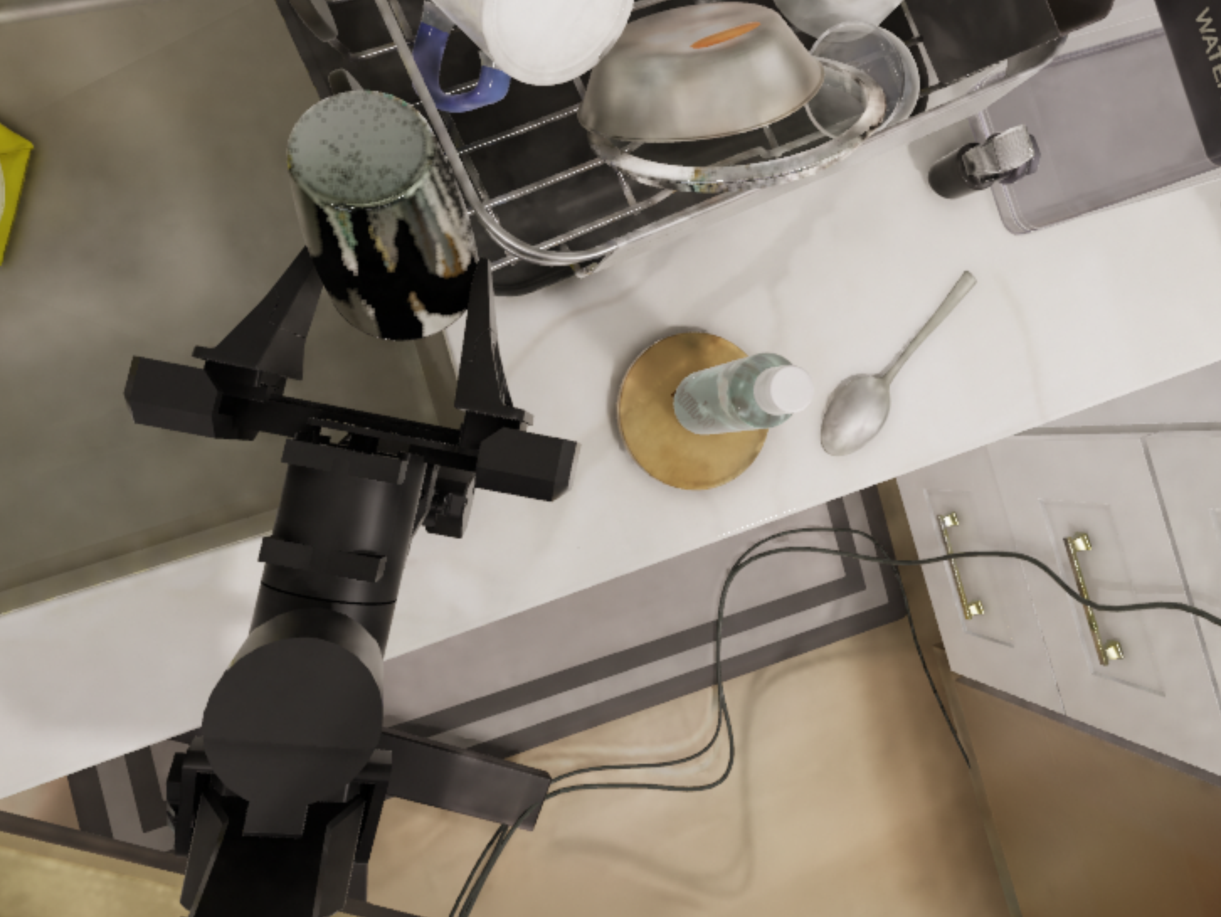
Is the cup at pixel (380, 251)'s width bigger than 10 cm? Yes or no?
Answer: no
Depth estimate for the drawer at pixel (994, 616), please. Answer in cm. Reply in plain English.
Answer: The camera depth at the drawer at pixel (994, 616) is 137.7 cm.
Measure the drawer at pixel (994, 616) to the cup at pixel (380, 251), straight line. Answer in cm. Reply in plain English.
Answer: The estimated distance from the cup at pixel (380, 251) to the drawer at pixel (994, 616) is 119.7 cm.
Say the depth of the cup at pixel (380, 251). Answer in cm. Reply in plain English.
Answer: From the viewpoint of this photo, the cup at pixel (380, 251) is 37.6 cm away.
